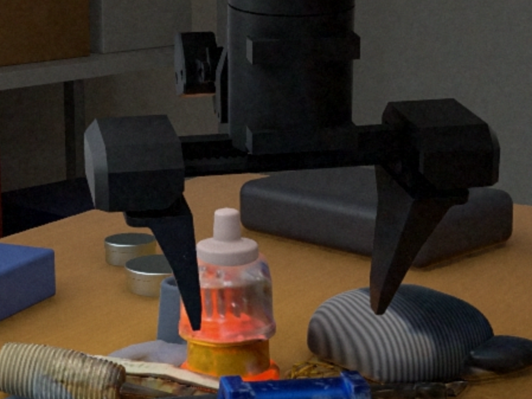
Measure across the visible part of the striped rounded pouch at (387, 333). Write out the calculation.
True size ≈ 11.0 cm
Endpoints: (306, 333), (493, 333)
Size in pixels = 493 − 306 = 187 px
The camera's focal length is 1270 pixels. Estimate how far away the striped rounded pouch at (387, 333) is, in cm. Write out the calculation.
Distance from the camera = focal length × true size ÷ size in pixels = 1270 × 11.0 ÷ 187 = 74.7 cm
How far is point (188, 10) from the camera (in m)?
2.262
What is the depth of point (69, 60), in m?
2.026
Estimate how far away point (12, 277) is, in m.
0.858
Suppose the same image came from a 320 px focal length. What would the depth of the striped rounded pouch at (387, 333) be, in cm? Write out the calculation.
Distance from the camera = focal length × true size ÷ size in pixels = 320 × 11.0 ÷ 187 = 18.8 cm
